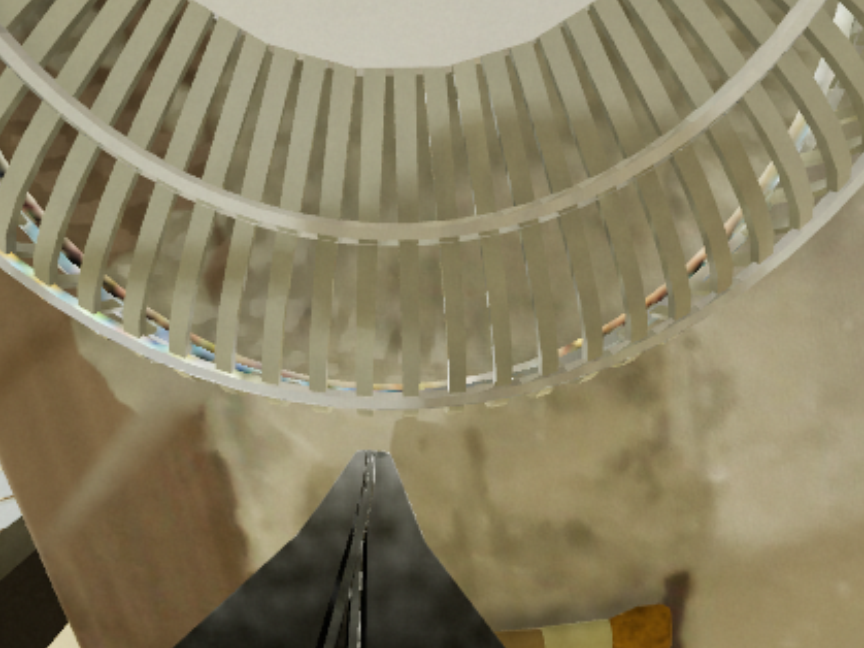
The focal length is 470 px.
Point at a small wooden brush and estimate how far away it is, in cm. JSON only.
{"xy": [652, 624], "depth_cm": 12.9}
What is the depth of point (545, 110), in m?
0.062
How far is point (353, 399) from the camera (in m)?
0.080
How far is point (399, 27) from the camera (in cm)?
5.9
